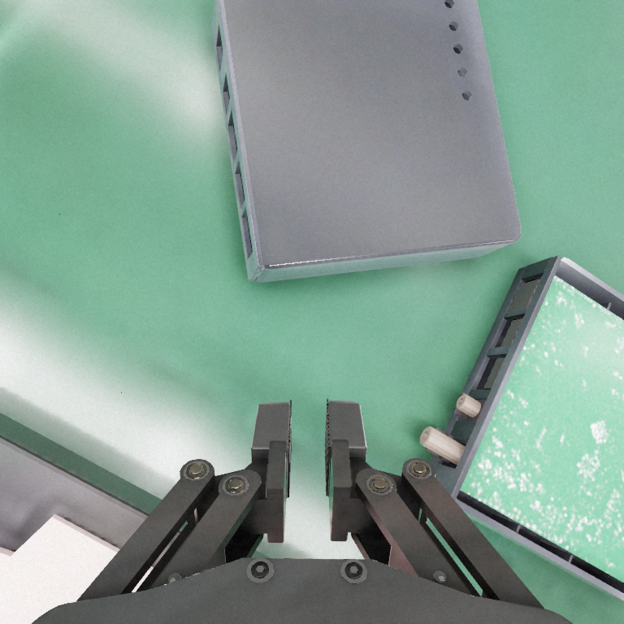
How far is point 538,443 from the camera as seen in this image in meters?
0.219

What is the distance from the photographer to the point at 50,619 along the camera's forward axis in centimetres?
8.8

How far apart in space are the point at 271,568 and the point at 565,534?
0.167 metres

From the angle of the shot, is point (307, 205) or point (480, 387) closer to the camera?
point (307, 205)

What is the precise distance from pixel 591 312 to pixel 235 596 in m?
0.199

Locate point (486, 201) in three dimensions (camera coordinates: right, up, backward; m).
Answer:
(0.070, 0.044, -0.219)

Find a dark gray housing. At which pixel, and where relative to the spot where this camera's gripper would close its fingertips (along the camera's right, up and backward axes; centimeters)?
(400, 176), offset (3.5, 8.0, -6.1)

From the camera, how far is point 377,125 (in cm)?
21.2

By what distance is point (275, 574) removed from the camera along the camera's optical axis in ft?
0.314

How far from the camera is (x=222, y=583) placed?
0.309ft

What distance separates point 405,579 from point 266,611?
2.5cm

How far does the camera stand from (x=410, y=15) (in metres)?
0.222

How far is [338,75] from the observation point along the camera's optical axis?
21.1 cm

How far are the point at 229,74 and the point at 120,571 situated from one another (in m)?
0.168

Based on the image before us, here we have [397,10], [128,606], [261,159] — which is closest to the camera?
[128,606]

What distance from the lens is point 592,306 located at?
0.233 metres

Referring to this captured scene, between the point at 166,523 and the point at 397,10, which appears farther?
the point at 397,10

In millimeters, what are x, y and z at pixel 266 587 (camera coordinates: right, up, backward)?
(-8, -47, -94)
